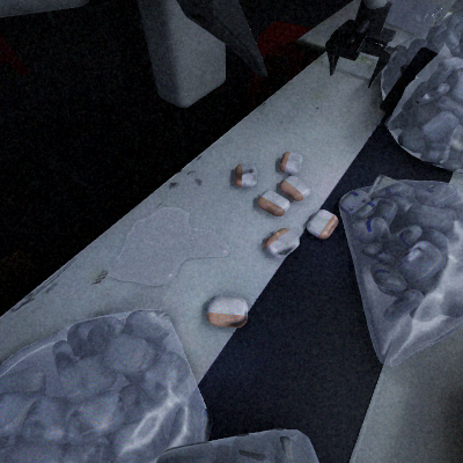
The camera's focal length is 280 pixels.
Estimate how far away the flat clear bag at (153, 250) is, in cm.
46.9
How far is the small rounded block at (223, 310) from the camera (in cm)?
42.0
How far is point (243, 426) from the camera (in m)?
0.35
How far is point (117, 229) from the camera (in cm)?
52.1
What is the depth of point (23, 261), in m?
1.06
